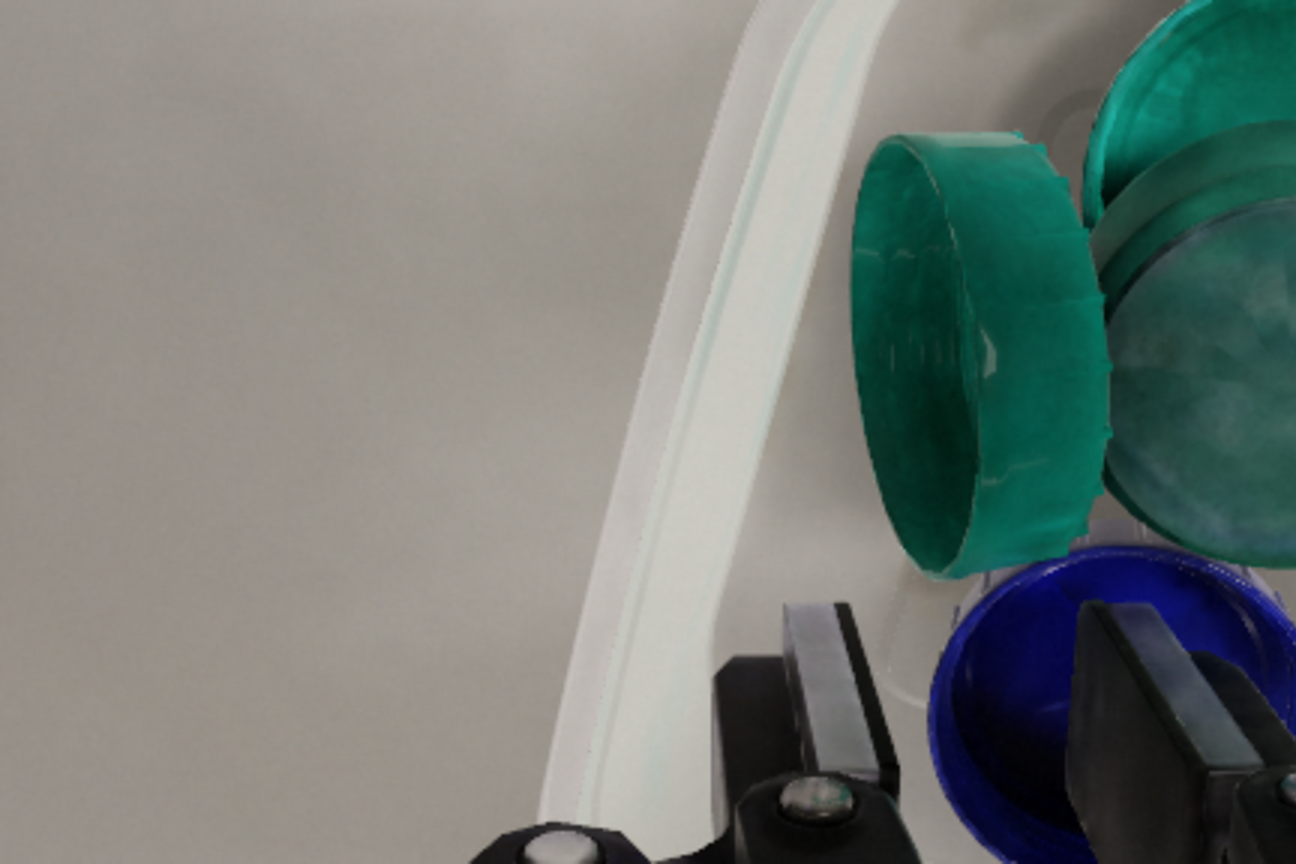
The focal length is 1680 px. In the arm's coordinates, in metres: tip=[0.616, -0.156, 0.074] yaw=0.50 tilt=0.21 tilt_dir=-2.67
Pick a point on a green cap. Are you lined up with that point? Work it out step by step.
Green cap: pixel (955, 337)
Going straight down, the gripper lands at: (963, 645)
Gap right in the picture ≈ -0.003 m
Gap up in the picture ≈ 0.034 m
Picture right, in the arm's axes = (cos(yaw), sin(yaw)) = (cos(0.50), sin(0.50)) = (0.878, 0.479)
Picture up, in the arm's axes = (-sin(yaw), cos(yaw)) = (-0.479, 0.878)
Move = gap right × picture right + gap up × picture up = -0.003 × (0.878, 0.479) + 0.034 × (-0.479, 0.878) = (-0.019, 0.028) m
Goal = tip + move = (0.616, -0.156) + (-0.019, 0.028) = (0.597, -0.128) m
Distance to move = √((-0.019)² + 0.028²) = 0.034 m
Lined up (within 0.02 m)? 0.034 ≥ 0.02, so no
